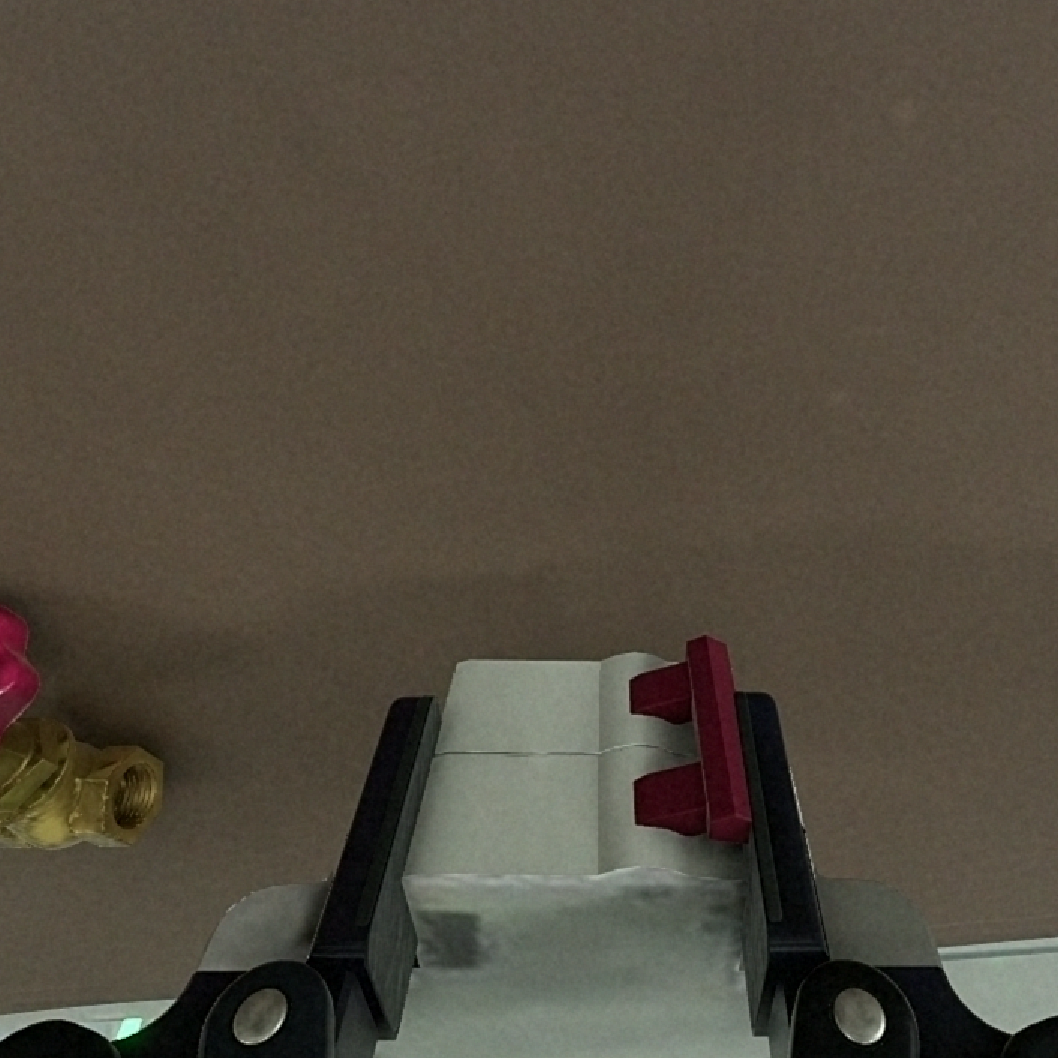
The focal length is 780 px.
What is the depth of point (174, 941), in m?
0.289
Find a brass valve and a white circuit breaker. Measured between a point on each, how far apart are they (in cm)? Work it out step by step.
Brass valve: at (42, 768), depth ≈ 18.6 cm
White circuit breaker: at (613, 802), depth ≈ 10.4 cm
Offset across the image ≈ 14.1 cm
Depth offset = 18.6 - 10.4 = 8.2 cm
Total distance = √(offset across the image² + depth offset²) = √(14.1² + 8.2²) = 16.3 cm
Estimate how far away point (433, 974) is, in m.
0.110
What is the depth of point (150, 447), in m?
0.159
